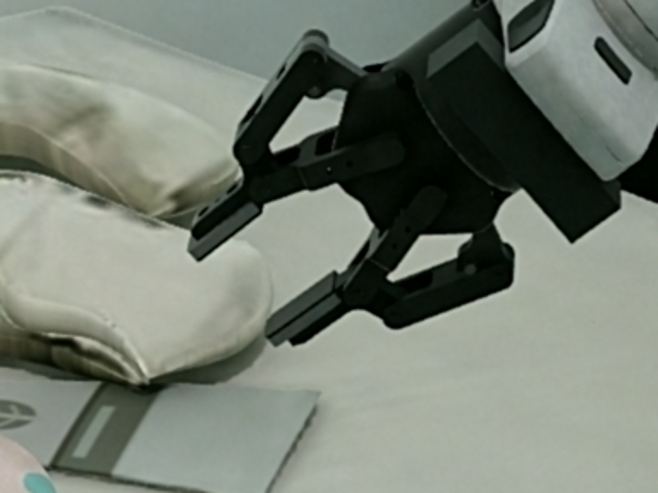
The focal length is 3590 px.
i need the depth for the grey printed packet located at (110, 419)
Measure in feet. Digits only.
Answer:
6.2
Distance of the spot at pixel (377, 54) from the lens in feet? Digits only.
Answer:
9.6
The grey printed packet located at (110, 419) is how far from the spot at pixel (457, 347) in feet? Digits only.
Answer:
0.7
The spot at pixel (614, 287) is it farther from camera than the spot at pixel (401, 4)? Answer yes or no.
Answer:
No.
Depth check: is the spot at pixel (212, 109) in front of the spot at pixel (457, 347) from the camera's point of view? Answer yes or no.
Answer:
No.
What distance separates the spot at pixel (88, 480) from the camera in feet? Digits only.
Answer:
6.0
